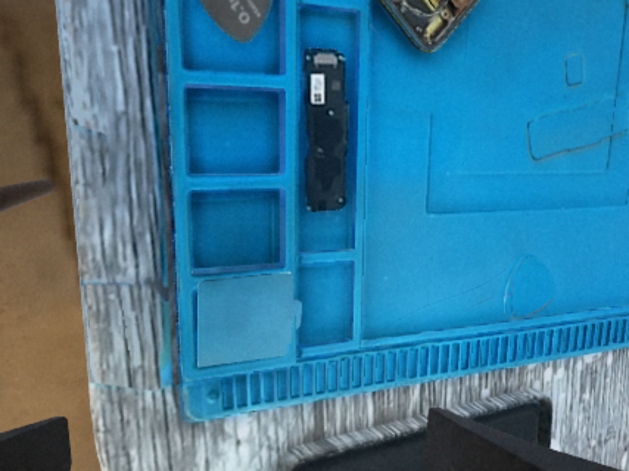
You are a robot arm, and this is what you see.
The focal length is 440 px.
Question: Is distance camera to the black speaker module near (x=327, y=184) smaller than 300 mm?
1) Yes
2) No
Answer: 1

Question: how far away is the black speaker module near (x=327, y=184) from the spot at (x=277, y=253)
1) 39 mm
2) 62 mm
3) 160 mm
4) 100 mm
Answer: 1

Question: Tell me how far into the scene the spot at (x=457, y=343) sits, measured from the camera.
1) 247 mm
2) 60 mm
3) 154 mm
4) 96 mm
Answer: 1

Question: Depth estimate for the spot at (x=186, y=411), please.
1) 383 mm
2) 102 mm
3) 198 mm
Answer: 3

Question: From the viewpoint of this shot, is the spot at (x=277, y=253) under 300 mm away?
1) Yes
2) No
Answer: 1

